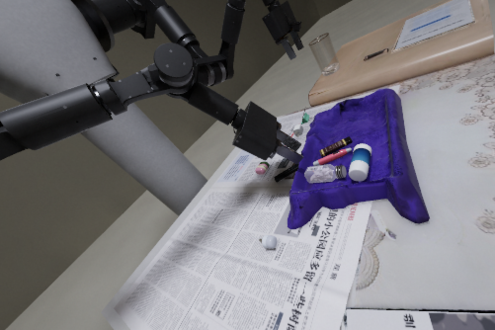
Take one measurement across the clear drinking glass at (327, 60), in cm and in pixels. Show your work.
True size ≈ 15.2 cm
Opposite edges: (317, 37), (334, 73)
Size in pixels = sqrt((334 - 317)^2 + (73 - 37)^2) = 40 px
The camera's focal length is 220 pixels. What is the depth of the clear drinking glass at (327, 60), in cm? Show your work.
Depth = focal length * true size / size in pixels = 220 * 15.2 / 40 = 83.6 cm
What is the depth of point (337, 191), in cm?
41.1
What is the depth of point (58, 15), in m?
0.580
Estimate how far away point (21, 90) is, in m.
0.552
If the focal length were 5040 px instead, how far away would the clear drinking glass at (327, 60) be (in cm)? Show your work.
Depth = focal length * true size / size in pixels = 5040 * 15.2 / 40 = 1915.2 cm
